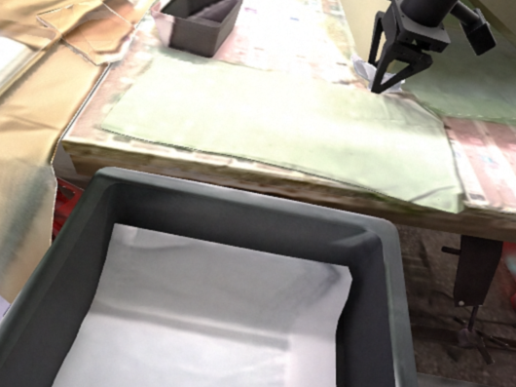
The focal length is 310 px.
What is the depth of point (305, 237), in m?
0.334
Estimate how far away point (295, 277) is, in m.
0.330
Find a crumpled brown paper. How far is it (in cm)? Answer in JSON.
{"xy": [87, 23], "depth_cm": 61.1}
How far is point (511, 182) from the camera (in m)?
0.547
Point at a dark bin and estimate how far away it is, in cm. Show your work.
Location: (186, 6)
Edge pixels: (151, 7), (233, 28)
Size in pixels = √((233 - 151)² + (28 - 7)²) = 85 px
Actual size ≈ 19.3 cm
Distance = focal length × actual size / size in pixels = 310 × 19.3 / 85 = 70.4 cm
